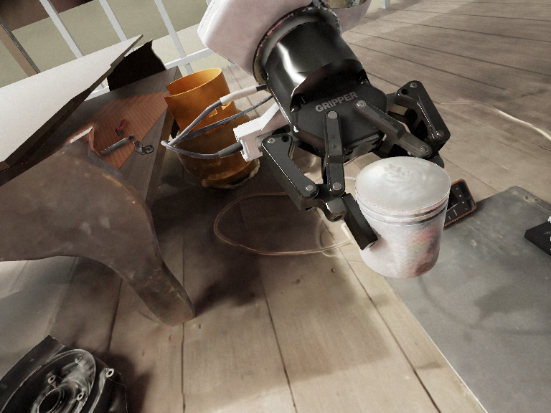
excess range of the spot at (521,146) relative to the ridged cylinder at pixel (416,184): 54 cm
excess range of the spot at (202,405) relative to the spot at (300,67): 26 cm
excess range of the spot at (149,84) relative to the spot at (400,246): 89 cm
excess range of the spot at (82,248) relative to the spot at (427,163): 27 cm
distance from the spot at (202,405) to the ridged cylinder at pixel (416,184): 50 cm
